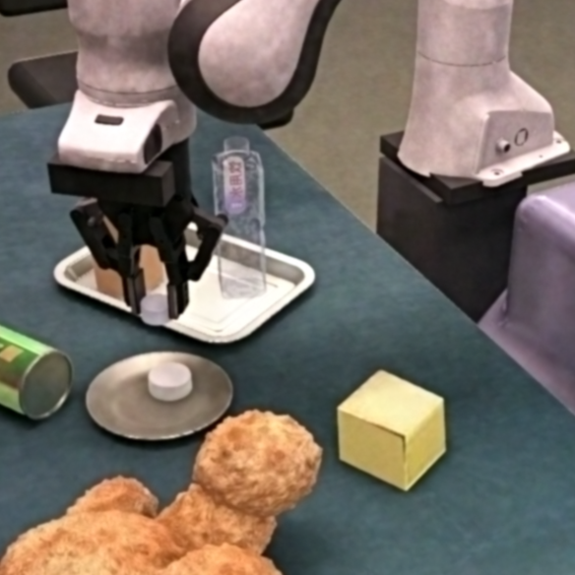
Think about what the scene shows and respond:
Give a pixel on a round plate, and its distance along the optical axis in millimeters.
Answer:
(133, 415), 1046 millimeters

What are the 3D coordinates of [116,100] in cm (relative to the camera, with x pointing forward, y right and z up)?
(87.5, -12.6, 13.7)

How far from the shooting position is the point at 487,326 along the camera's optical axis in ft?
4.762

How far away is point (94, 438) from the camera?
1021 mm

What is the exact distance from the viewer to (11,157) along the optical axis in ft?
4.960

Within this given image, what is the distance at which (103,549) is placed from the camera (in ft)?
2.503

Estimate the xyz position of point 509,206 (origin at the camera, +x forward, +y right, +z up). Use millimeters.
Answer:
(1466, 286, 104)

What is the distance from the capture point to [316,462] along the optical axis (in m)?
0.829

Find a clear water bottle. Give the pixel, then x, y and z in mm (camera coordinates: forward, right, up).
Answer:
(246, 228), at (1169, -41, 58)

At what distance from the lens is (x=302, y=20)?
0.768m

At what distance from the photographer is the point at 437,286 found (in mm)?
1475

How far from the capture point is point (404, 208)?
148.3 centimetres

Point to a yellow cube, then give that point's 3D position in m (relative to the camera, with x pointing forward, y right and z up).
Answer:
(411, 433), at (0.930, 0.102, -0.121)
